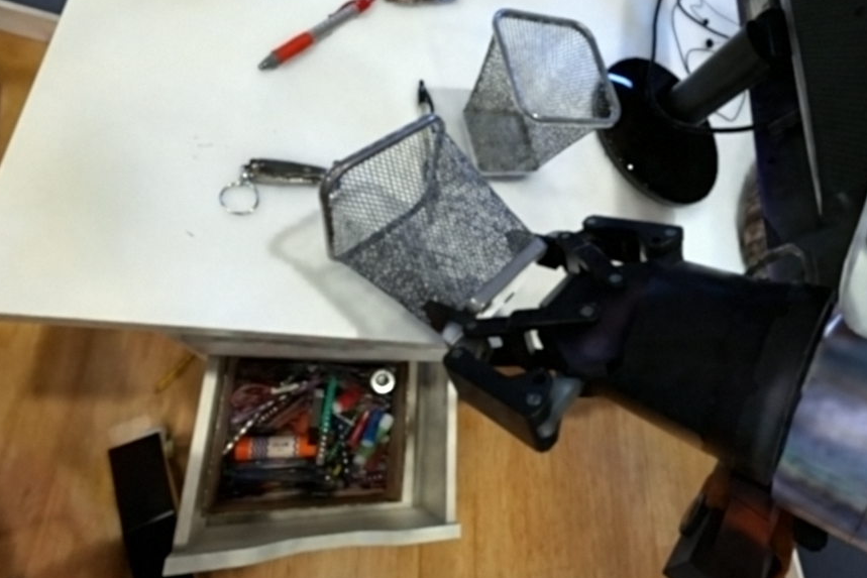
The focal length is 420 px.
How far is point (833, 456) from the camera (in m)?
0.116
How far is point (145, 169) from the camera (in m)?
0.292
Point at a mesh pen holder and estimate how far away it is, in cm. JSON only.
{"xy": [509, 133], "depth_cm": 43.1}
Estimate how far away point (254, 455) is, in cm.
54.6
